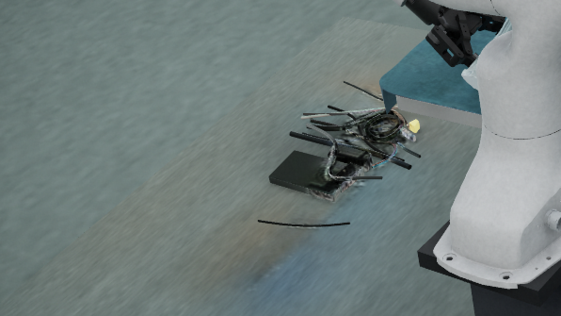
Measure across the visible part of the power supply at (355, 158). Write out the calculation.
True size ≈ 8.5 cm
Edges: (337, 154), (372, 163)
Size in pixels = √((372 - 337)² + (163 - 154)²) = 36 px
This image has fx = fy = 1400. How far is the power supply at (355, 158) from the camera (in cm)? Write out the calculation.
Distance from the camera = focal length × true size / size in pixels = 1400 × 8.5 / 36 = 330.6 cm
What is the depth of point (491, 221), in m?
1.612
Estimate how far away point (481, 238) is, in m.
1.621
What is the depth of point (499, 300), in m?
1.754
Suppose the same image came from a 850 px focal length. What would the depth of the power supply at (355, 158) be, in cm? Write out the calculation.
Distance from the camera = focal length × true size / size in pixels = 850 × 8.5 / 36 = 200.7 cm
